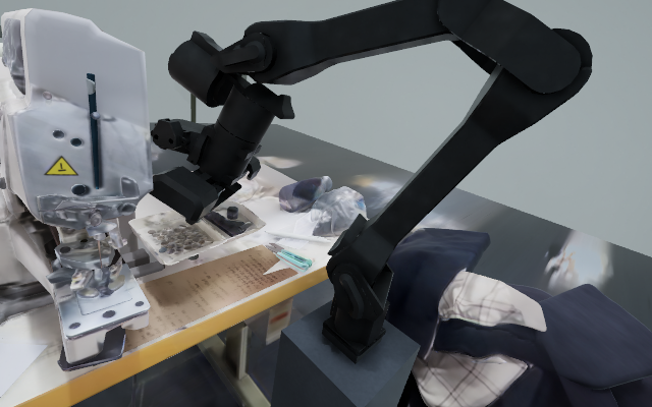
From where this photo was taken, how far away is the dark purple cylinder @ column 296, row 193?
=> 72.5cm.
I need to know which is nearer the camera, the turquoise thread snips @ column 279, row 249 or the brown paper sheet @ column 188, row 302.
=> The brown paper sheet.
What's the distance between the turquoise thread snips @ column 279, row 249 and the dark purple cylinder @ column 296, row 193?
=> 18.2cm.
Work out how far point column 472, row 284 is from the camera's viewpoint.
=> 58.4cm.
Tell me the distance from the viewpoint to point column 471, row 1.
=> 24.1cm.
